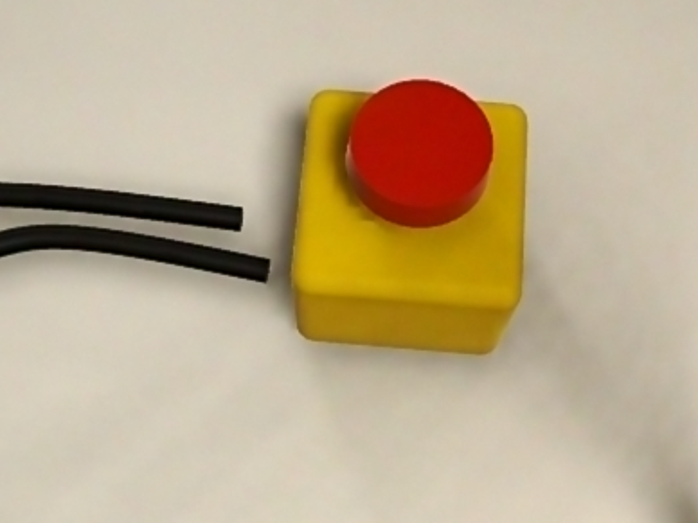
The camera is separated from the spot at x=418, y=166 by 11 inches.
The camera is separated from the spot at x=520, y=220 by 12 inches.
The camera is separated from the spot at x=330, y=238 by 12 inches.
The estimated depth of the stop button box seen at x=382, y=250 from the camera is 12 inches.
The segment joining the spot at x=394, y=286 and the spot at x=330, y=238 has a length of 1 inch.
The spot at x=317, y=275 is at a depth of 12 inches.
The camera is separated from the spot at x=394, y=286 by 12 inches.
